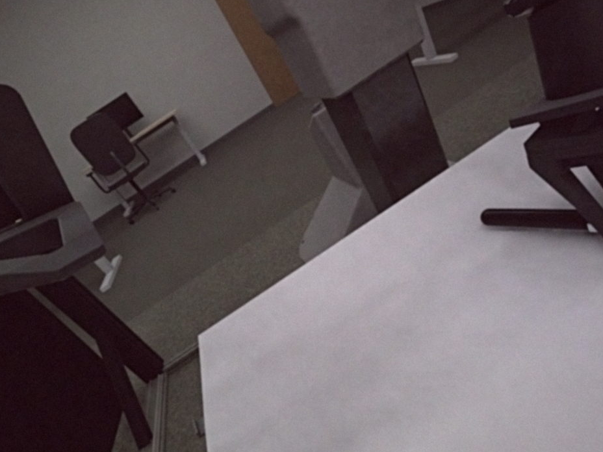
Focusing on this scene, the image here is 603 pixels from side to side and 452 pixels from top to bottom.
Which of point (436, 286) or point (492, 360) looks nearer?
point (492, 360)

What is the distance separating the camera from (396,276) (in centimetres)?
34.0

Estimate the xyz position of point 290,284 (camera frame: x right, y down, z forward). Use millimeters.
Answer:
(-13, 68, 414)

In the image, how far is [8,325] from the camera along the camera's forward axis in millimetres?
1097

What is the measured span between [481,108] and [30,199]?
2196mm

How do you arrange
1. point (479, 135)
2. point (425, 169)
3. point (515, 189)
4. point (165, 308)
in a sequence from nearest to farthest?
point (515, 189) < point (425, 169) < point (479, 135) < point (165, 308)

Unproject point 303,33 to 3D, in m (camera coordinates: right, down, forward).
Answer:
(0.002, -0.262, 0.496)

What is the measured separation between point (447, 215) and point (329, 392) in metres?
0.212

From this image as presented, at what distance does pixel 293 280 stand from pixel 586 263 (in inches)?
10.39

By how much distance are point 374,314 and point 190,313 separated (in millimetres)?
1620

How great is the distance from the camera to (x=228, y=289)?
1.764 meters

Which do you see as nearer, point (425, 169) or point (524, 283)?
point (524, 283)

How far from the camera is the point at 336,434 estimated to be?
245 millimetres

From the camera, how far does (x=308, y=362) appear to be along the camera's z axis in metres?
0.308

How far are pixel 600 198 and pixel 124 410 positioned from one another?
1353 mm

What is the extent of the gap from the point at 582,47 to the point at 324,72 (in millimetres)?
353

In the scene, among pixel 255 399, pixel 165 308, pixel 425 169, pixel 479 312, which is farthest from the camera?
pixel 165 308

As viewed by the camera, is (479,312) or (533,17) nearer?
(533,17)

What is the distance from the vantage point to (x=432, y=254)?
0.340 meters

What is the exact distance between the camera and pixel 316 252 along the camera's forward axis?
36.31 inches

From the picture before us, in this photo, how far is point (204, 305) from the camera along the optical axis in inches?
69.26

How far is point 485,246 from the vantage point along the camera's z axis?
31.6 cm

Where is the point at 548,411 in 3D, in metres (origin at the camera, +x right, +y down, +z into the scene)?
(0.133, 0.101, 0.200)
